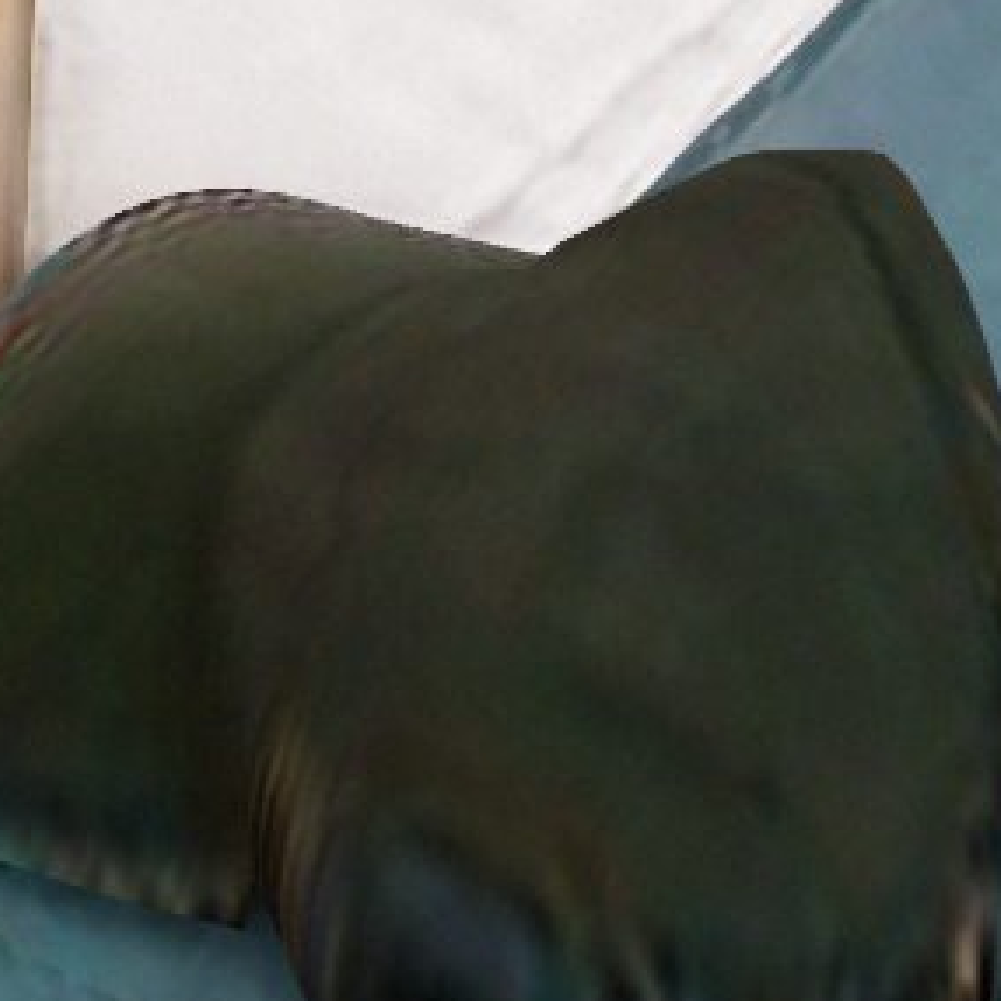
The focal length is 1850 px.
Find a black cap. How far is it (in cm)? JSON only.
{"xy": [386, 568], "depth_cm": 28.9}
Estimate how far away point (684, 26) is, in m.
0.41
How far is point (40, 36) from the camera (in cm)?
40.6
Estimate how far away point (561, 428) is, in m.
0.29
